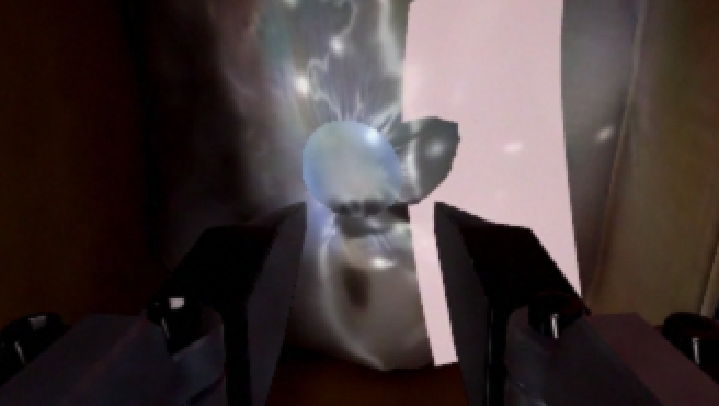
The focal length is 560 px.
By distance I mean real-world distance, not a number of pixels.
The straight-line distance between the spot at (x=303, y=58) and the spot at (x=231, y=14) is 6.2 cm.
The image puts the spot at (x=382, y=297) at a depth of 44.0 cm.
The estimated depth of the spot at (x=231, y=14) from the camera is 37.7 cm.
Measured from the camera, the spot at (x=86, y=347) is 4.7 cm away.
